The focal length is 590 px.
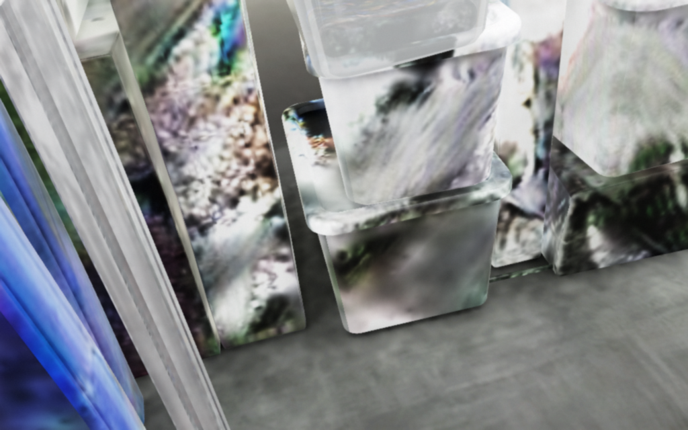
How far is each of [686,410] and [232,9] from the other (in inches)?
32.43

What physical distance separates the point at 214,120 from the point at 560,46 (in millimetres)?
519

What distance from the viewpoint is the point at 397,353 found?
0.984 meters

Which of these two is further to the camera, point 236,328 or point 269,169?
point 236,328

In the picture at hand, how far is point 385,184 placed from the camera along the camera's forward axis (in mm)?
825

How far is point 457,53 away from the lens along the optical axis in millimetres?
699

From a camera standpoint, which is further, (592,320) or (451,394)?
(592,320)

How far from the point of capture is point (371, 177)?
81.4 centimetres

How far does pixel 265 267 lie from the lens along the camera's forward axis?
946 mm

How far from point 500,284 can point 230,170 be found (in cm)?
55.0

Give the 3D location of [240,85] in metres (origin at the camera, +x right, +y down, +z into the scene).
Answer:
(-0.133, -0.167, 0.757)

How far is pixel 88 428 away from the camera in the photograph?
0.626 m

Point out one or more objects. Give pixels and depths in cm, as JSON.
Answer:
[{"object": "tall mottled box", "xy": [256, 302], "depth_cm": 98.4}]

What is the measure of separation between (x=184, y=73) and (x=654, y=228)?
839 mm

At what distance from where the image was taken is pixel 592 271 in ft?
3.545

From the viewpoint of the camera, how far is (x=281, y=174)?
4.881ft

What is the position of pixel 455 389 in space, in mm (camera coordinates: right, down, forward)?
(173, 271, 913)

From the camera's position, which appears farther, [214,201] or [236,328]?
[236,328]
